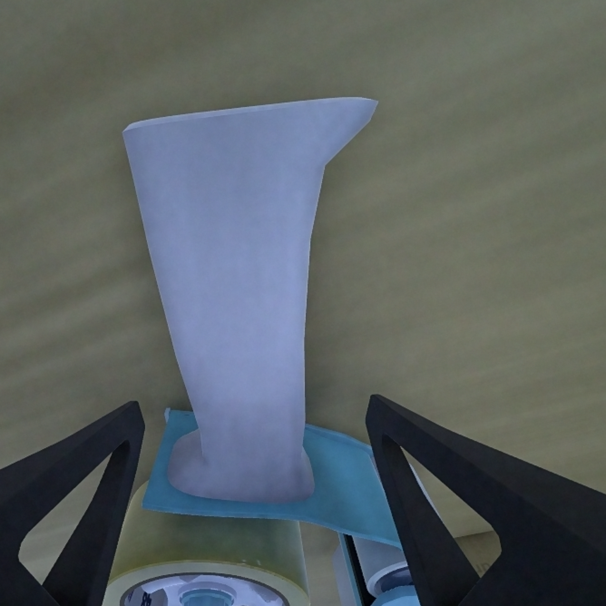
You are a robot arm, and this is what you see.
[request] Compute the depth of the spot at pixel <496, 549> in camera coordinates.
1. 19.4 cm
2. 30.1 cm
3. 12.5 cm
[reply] 1
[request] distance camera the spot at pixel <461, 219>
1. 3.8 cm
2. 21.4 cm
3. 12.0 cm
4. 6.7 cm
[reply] 3
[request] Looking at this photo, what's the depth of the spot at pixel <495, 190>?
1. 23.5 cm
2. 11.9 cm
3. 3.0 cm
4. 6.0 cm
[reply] 2
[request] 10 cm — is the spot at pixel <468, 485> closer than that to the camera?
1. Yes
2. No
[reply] 1
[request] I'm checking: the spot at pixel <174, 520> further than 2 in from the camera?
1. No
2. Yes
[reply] 2
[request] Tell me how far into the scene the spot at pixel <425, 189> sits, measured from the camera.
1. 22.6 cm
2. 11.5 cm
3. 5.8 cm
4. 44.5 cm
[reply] 2
